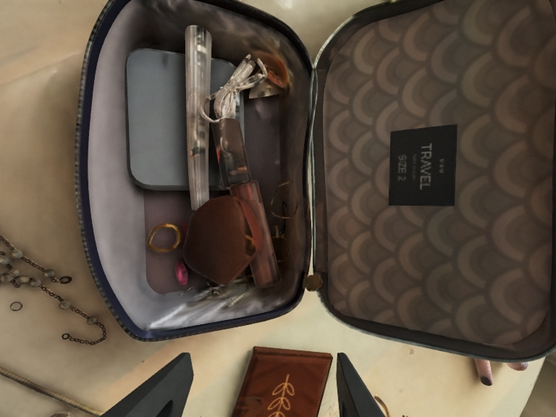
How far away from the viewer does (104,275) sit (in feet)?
0.46

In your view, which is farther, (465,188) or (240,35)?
(240,35)

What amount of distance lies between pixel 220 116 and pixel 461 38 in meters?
0.14

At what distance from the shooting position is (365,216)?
0.14 m

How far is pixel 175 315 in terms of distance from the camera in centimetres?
15.3

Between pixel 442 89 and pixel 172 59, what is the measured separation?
16.7cm

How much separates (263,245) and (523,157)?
0.15 m

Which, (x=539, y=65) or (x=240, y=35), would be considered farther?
(x=240, y=35)

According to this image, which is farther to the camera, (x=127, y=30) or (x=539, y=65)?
(x=127, y=30)

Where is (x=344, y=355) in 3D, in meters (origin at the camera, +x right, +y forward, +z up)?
(0.027, 0.089, -0.058)

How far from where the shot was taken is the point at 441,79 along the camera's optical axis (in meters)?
0.12

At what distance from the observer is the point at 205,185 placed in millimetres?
160

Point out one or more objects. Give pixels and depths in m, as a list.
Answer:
- snake chain (75, 405): 0.171 m
- clear makeup tube (196, 49): 0.152 m
- reddish lip gloss tube (268, 263): 0.169 m
- reddish-brown rounded polygon (223, 250): 0.150 m

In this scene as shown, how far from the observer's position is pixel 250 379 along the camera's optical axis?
0.19m

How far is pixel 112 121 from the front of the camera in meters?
0.15

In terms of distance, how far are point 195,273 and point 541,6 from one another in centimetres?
24.2

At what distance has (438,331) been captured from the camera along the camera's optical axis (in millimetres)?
115

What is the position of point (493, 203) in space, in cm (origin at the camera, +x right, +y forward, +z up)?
(10.7, 10.3, 0.2)
